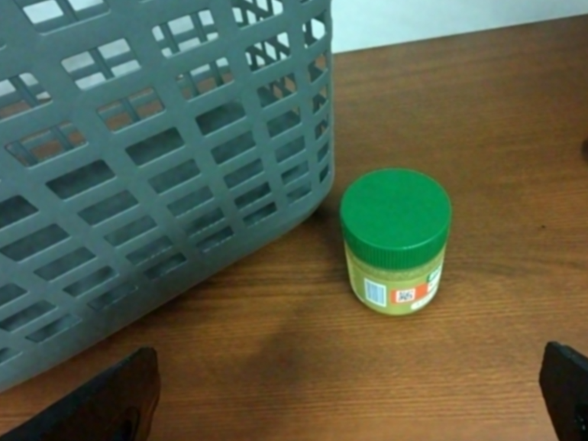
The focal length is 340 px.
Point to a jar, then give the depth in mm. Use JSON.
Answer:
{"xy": [406, 298], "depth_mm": 220}

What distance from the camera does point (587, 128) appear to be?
0.317m

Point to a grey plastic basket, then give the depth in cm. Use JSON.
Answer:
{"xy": [218, 199], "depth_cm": 22.5}

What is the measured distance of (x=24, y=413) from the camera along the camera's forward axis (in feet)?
0.868

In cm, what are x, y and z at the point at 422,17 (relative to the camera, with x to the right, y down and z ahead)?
(19.4, -30.5, 48.3)

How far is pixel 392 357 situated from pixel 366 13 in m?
0.474

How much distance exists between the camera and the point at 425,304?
23.9 cm

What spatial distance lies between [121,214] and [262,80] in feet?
0.346

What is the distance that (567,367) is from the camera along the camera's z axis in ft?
0.244

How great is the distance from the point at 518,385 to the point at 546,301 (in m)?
0.063

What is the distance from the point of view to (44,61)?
0.134 metres

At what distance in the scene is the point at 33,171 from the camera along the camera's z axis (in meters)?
0.161

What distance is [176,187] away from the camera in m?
0.203

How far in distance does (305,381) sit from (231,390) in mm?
49

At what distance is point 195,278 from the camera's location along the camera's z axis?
0.277 m

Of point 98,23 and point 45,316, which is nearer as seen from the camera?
point 98,23

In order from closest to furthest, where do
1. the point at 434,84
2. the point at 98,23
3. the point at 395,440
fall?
the point at 98,23, the point at 395,440, the point at 434,84

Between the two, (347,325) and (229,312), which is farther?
(229,312)

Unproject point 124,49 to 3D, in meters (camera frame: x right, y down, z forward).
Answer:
(-0.262, -0.268, 0.547)
